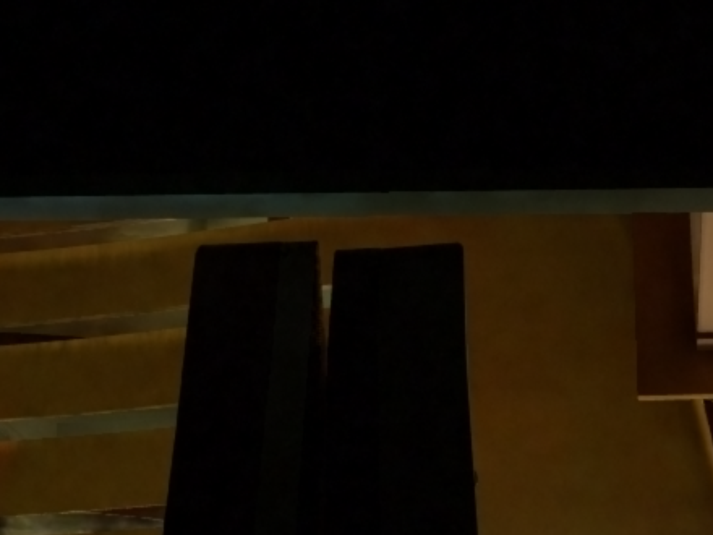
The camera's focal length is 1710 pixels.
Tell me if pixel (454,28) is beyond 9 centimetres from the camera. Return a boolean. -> true
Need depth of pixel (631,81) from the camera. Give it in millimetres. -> approximately 141 millimetres
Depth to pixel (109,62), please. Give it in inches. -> approximately 5.8 inches
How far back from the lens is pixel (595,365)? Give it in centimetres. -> approximately 65.3 centimetres
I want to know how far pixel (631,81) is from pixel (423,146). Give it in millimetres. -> approximately 18 millimetres
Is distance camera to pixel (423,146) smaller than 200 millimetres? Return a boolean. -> true
